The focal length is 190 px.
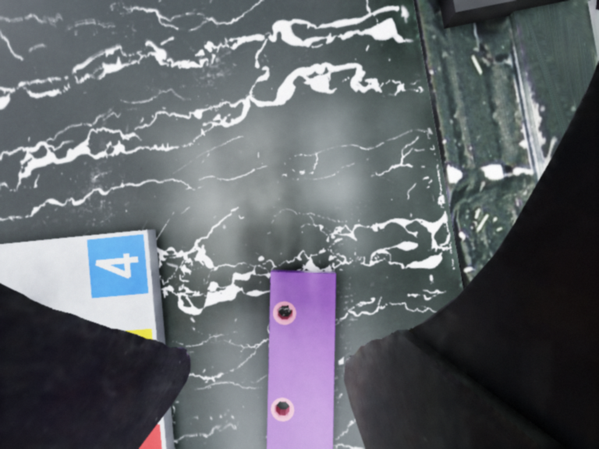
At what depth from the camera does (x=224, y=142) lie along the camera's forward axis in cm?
14.5

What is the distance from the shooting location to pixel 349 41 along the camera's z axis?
14.2 centimetres

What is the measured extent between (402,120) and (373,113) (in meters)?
0.022

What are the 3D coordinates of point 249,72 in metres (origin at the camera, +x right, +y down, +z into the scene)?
(-0.039, -0.119, 0.144)

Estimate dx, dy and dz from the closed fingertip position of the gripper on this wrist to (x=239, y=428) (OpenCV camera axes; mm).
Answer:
(-32, 104, 62)

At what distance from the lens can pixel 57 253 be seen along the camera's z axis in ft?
0.458

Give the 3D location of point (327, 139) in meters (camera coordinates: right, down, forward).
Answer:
(0.022, -0.065, 0.142)

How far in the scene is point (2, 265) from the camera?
0.141m

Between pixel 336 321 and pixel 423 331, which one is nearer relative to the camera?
pixel 423 331

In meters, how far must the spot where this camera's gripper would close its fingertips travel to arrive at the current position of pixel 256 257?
0.072

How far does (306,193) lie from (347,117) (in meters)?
0.066

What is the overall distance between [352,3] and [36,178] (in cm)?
28.6

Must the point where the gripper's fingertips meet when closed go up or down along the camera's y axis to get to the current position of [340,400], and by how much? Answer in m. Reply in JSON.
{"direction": "down", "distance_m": 0.080}

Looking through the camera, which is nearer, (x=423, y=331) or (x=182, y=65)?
(x=423, y=331)

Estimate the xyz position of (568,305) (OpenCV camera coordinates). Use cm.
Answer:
(2.6, 0.8, 1.8)

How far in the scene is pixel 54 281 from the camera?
13.9cm

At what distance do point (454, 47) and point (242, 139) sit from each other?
17.8 centimetres

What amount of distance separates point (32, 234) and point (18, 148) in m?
0.071

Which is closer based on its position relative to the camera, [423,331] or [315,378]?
[423,331]

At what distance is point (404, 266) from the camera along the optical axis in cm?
13.9

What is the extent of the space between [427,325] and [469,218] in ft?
0.493

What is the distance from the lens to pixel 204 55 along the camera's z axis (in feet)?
0.478

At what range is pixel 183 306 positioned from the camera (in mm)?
145

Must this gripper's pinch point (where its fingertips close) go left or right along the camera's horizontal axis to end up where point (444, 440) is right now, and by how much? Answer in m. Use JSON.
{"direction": "right", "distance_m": 0.037}

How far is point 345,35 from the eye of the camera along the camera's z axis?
142 mm
